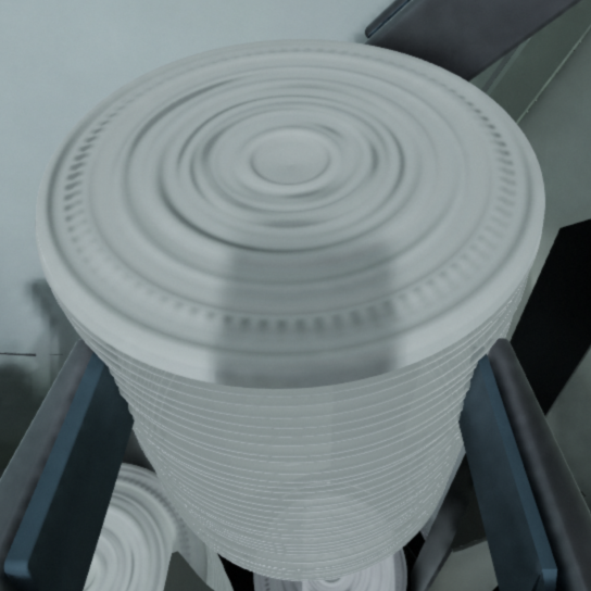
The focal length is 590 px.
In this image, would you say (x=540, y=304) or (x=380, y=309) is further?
(x=540, y=304)

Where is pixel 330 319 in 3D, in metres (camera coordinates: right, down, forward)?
(0.005, 0.004, 0.089)

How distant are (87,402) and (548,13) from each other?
0.12 metres

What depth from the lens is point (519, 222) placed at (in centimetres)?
10.2

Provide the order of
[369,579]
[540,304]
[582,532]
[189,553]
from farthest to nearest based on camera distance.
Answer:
1. [369,579]
2. [540,304]
3. [189,553]
4. [582,532]

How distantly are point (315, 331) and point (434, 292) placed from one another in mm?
20

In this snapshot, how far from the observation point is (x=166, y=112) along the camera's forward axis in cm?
12.6

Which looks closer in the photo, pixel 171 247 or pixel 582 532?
pixel 582 532

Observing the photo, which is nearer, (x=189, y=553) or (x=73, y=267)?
(x=73, y=267)

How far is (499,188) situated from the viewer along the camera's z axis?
106 millimetres

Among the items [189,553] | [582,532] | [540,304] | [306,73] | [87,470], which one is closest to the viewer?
[582,532]

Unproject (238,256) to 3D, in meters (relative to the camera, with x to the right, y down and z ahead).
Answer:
(-0.009, -0.006, 0.098)

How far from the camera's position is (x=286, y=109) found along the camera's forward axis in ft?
0.41

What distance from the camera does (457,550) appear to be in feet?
0.61

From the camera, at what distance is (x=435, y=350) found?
0.09 meters

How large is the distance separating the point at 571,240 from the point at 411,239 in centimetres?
20.8

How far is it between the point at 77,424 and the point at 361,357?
0.153 ft

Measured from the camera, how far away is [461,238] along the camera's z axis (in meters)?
0.10

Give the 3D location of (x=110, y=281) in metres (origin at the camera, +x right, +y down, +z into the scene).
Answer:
(-0.030, -0.002, 0.097)

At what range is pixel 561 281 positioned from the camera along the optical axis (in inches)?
11.69

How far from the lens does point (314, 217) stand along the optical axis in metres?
0.10

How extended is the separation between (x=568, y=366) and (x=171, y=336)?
11.98 inches
